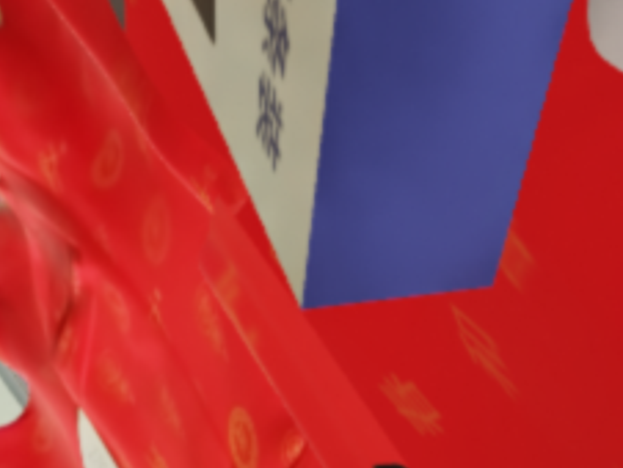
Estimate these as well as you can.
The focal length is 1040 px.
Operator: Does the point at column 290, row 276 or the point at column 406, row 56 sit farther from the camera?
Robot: The point at column 290, row 276, by depth.
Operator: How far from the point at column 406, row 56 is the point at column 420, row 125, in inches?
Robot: I get 0.4 inches.
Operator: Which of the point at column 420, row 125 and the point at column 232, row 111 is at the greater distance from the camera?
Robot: The point at column 232, row 111 is more distant.
